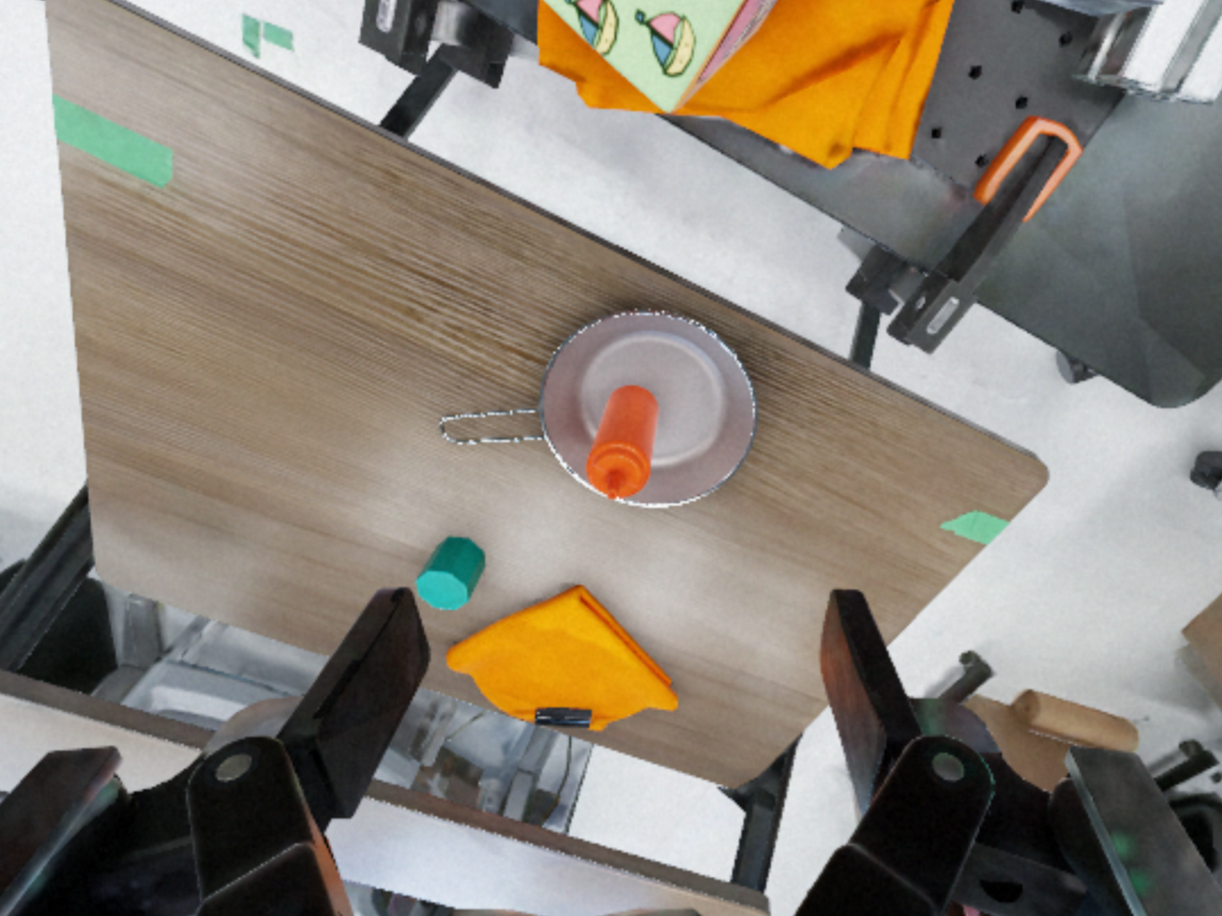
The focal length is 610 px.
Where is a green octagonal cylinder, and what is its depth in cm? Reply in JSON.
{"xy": [445, 572], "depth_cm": 43.7}
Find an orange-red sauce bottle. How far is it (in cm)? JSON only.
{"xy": [613, 465], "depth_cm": 31.6}
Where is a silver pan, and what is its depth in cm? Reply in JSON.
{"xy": [715, 425], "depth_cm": 40.5}
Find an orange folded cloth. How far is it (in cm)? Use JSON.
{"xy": [554, 638], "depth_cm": 49.9}
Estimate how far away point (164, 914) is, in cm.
8.5
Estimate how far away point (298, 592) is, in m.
0.515
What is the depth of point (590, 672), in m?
0.520
